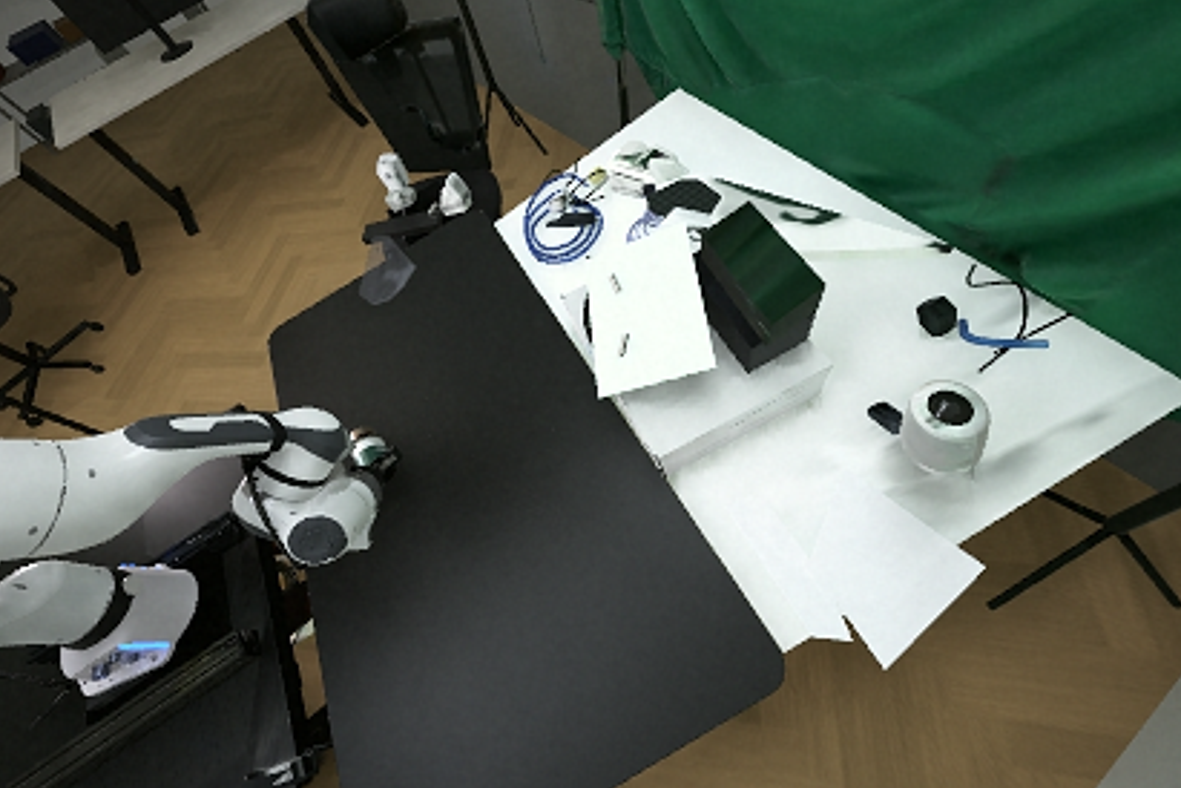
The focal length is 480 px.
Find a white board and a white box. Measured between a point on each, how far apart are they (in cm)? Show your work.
White board: at (650, 289), depth ≈ 87.9 cm
White box: at (742, 401), depth ≈ 84.0 cm
Difference across the image ≈ 25.2 cm
Depth difference = 87.9 − 84.0 = 3.9 cm
Distance = √(difference across the image² + depth difference²) = √(25.2² + 3.9²) = 25.5 cm
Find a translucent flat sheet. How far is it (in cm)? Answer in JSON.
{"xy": [395, 266], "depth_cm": 134.5}
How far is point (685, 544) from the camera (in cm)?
82.6
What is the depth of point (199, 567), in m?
0.932
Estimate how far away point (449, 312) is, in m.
1.225
